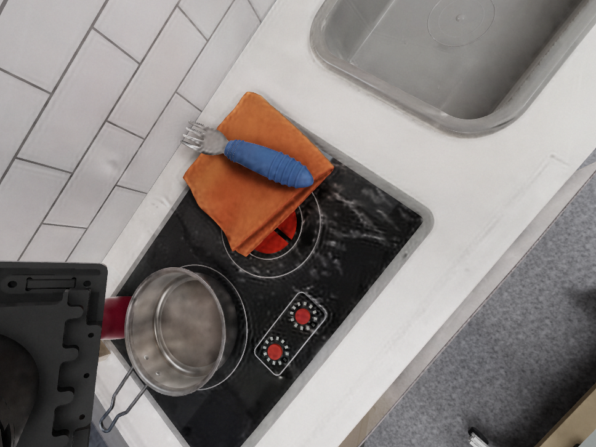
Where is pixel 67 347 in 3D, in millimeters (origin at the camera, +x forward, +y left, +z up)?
(140, 112, -60)

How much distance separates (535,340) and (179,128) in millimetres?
882

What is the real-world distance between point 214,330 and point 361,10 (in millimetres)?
324

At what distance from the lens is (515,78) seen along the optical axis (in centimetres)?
26.4

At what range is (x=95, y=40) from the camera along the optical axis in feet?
0.622

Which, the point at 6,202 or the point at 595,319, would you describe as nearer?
the point at 6,202

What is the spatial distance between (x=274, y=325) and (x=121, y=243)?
0.186m

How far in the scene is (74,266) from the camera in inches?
6.14

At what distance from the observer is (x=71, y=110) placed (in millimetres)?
202

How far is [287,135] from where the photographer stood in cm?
24.3

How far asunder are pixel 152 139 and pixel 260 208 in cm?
12.2

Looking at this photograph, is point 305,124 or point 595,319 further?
point 595,319

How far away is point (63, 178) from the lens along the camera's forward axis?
8.86 inches

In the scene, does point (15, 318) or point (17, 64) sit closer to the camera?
point (15, 318)

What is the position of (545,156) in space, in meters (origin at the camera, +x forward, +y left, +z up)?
(0.196, -0.163, 0.044)

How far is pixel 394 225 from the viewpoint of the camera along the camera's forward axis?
0.707ft

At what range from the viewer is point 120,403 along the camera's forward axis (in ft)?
0.907
